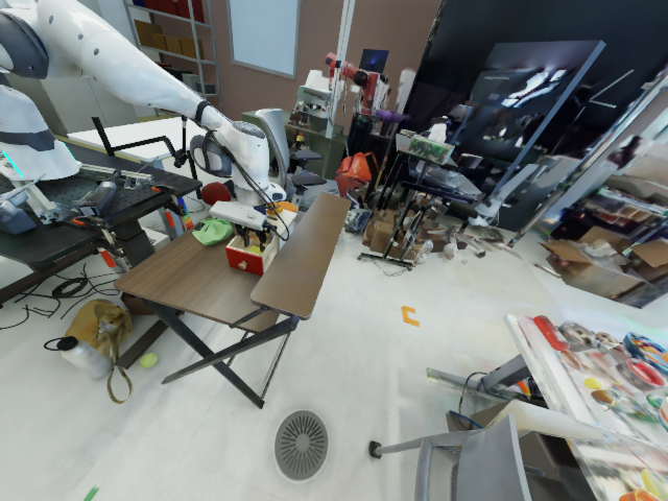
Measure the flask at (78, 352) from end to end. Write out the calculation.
Actual span ~ 27.2 cm
Edge pixels: (55, 338), (108, 371)
Span in the image = sqrt((108 - 55)**2 + (371 - 338)**2) = 62 px
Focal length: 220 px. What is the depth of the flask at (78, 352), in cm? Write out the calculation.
Depth = focal length * actual span / span in the image = 220 * 27.2 / 62 = 96.5 cm
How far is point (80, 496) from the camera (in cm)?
72.8
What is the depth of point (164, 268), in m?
0.646
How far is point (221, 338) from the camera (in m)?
1.199
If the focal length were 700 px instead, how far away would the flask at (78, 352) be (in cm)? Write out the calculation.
Depth = focal length * actual span / span in the image = 700 * 27.2 / 62 = 307.1 cm
